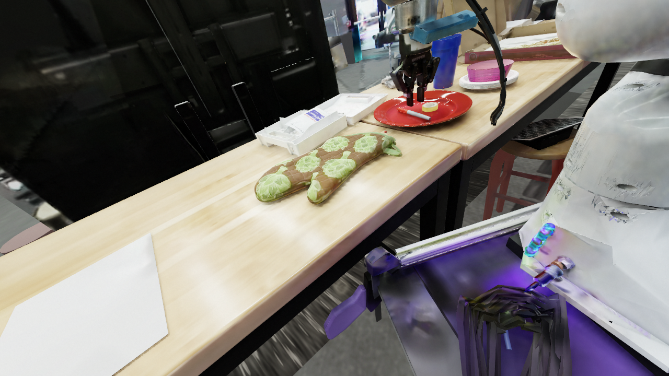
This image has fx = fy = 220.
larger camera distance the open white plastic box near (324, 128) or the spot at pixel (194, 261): the open white plastic box near (324, 128)
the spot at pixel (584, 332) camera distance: 29.1 cm
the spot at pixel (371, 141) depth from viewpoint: 51.4 cm
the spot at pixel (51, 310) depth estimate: 35.6 cm
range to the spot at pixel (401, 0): 37.8 cm
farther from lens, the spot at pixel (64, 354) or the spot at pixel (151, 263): the spot at pixel (151, 263)
